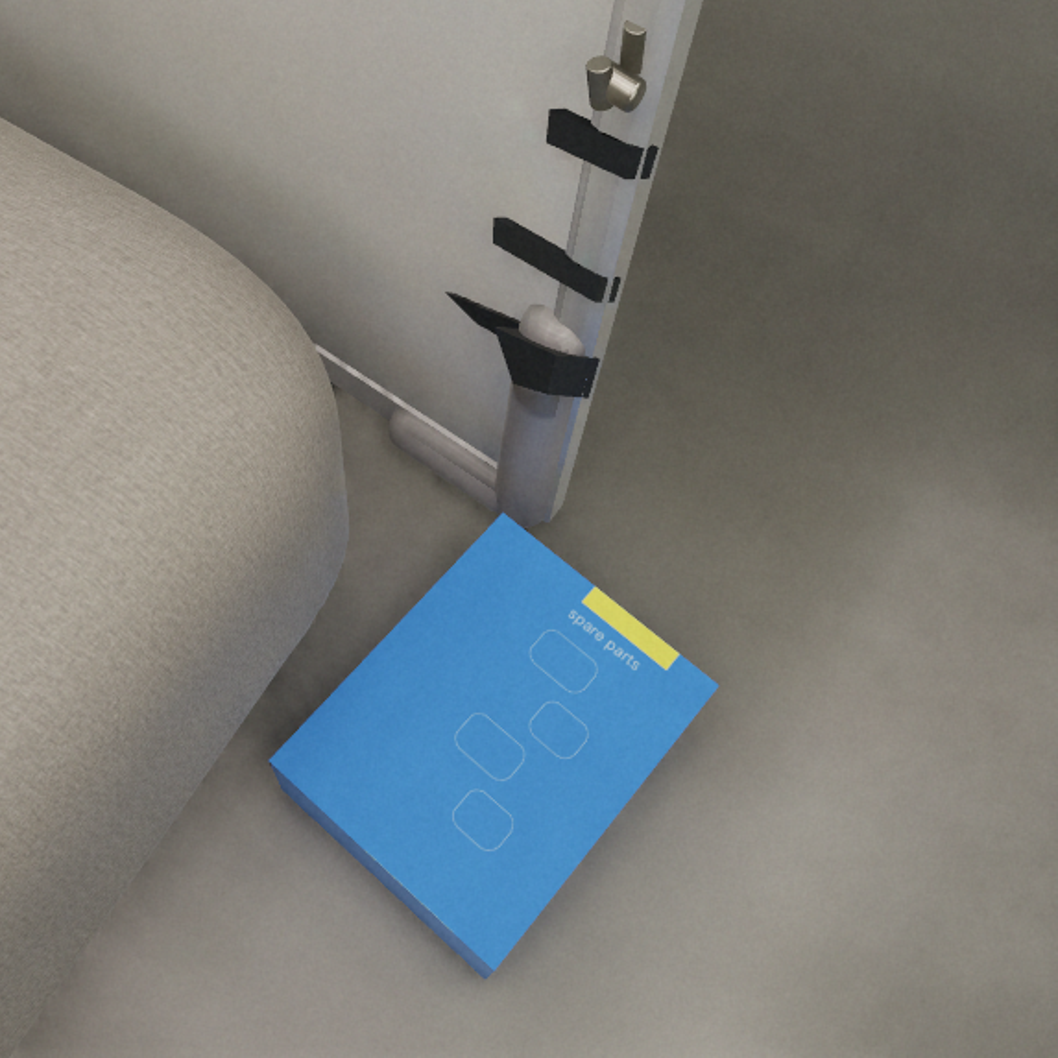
Side to side, the width of the blue carton is about 0.169 m.
